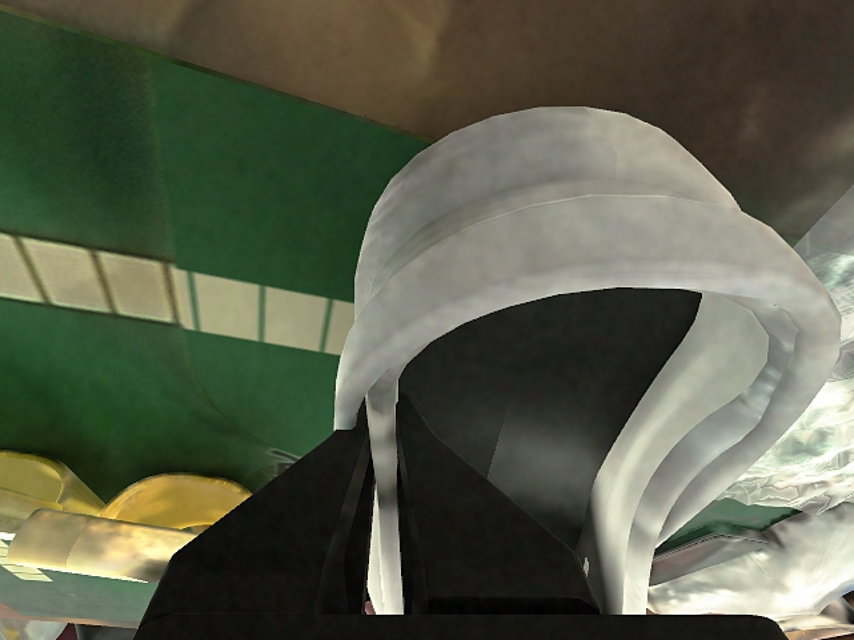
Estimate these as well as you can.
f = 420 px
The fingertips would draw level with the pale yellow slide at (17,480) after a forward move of 13.0 cm.
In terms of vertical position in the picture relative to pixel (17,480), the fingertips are further up.
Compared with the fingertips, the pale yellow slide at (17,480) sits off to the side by 29.6 cm left.
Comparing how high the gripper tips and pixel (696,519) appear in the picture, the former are higher.
